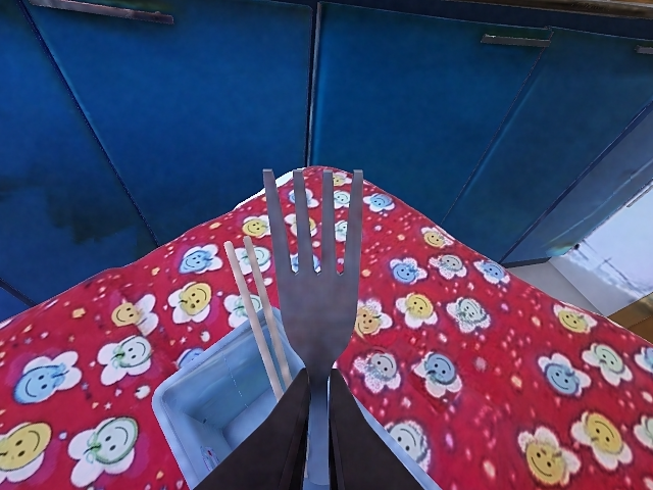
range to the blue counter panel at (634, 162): 34.7 inches
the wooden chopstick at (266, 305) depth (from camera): 5.3 inches
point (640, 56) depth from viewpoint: 23.4 inches
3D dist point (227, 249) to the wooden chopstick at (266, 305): 1.4 inches
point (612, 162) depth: 33.6 inches
